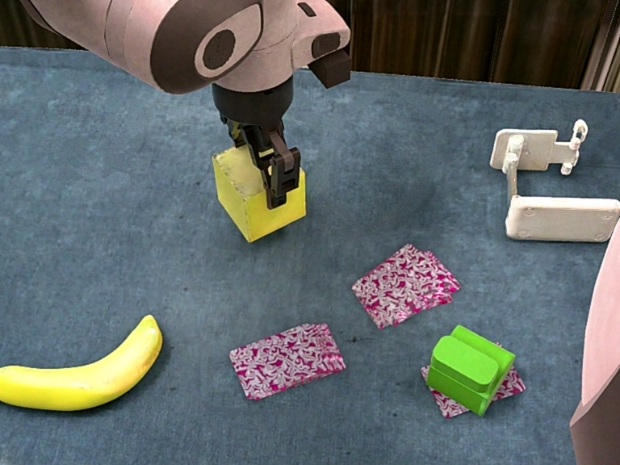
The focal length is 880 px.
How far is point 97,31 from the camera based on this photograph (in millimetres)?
638

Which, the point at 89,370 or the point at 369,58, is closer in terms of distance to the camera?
the point at 89,370

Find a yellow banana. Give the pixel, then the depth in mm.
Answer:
(104, 383), 817 mm

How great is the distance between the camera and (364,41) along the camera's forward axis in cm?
151.2

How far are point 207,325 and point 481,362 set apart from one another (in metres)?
0.278

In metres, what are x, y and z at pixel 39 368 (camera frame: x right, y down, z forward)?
(-0.266, 0.134, 0.863)

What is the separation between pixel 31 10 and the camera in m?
0.678

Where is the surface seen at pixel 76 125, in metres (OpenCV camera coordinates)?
(-0.285, -0.130, 1.066)

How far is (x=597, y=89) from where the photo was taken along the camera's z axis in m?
1.553

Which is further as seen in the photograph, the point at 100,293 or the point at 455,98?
the point at 455,98

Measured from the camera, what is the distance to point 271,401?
0.840m

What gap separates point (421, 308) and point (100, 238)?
0.357 meters

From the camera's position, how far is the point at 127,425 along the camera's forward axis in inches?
32.54

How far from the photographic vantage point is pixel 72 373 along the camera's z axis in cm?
82.0

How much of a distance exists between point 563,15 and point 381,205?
2.188ft

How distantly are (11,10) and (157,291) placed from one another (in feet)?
2.425

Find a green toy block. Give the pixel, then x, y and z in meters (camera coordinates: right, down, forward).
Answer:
(459, 358), at (0.137, 0.116, 0.803)

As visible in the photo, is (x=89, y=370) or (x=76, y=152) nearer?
(x=89, y=370)

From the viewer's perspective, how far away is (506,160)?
0.967m

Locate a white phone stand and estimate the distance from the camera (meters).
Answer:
[555,212], 0.913 meters
